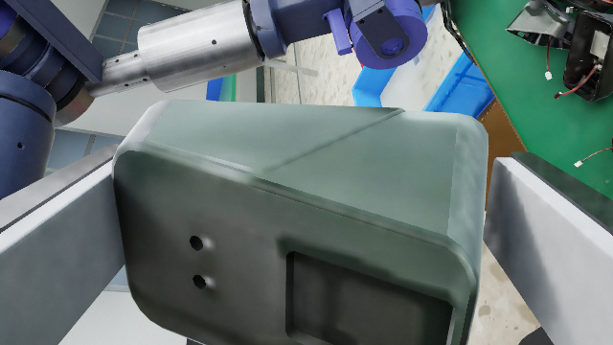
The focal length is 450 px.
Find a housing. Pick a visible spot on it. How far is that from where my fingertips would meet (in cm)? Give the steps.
Where the fingertips would meet: pixel (315, 195), depth ≈ 8.9 cm
Housing: pixel (592, 50), depth ≈ 36.8 cm
Ahead = object depth - fingertip depth = 36.8 - 8.9 = 27.9 cm
Right of the fingertips ≈ 23.3 cm
Down from the fingertips ≈ -10.5 cm
Straight-line distance = sqrt(ahead^2 + right^2 + down^2) = sqrt(27.9^2 + 23.3^2 + (-10.5)^2) = 37.8 cm
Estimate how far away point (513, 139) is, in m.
1.072
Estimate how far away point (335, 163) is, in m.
0.064
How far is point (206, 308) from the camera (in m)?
0.074
